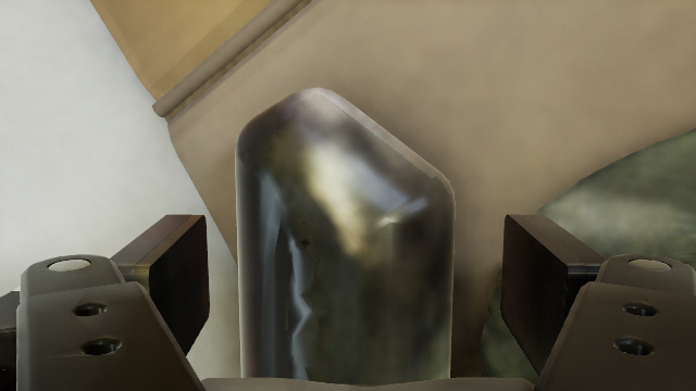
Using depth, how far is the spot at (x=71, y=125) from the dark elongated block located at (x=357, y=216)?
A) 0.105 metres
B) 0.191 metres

A

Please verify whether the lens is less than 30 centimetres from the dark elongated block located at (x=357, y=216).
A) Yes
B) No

A

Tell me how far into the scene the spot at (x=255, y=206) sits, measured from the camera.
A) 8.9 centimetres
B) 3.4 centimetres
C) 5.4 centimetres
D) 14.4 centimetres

D

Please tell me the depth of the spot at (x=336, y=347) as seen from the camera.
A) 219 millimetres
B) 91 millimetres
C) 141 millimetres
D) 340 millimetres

C

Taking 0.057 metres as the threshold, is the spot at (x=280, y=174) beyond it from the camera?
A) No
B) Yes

B

